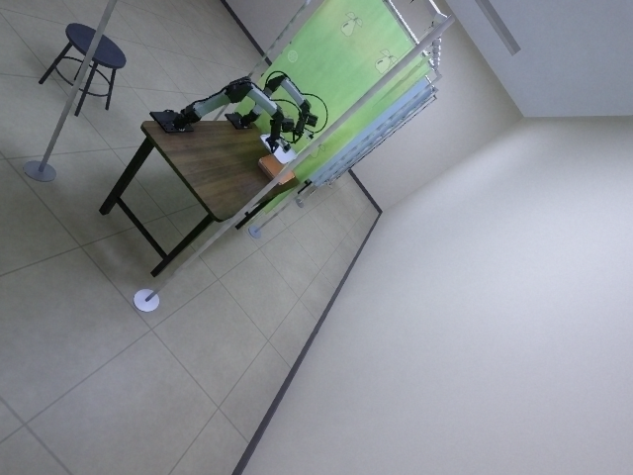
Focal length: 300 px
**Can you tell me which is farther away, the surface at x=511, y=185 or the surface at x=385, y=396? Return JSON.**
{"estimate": "surface at x=511, y=185"}

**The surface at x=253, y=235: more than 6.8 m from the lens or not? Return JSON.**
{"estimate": false}

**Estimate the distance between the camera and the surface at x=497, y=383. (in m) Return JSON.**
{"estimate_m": 1.03}

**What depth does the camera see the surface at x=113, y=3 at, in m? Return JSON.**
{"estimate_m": 1.15}

